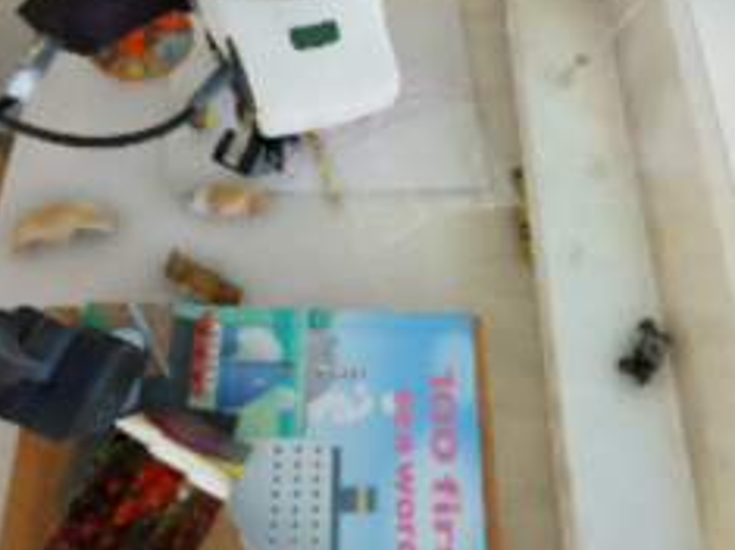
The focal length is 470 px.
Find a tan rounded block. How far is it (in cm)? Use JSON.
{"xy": [35, 220], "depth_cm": 35.0}
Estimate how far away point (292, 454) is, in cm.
28.6
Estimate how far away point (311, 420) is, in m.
0.29
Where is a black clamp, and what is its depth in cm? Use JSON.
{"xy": [20, 385], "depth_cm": 21.6}
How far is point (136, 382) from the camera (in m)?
0.29
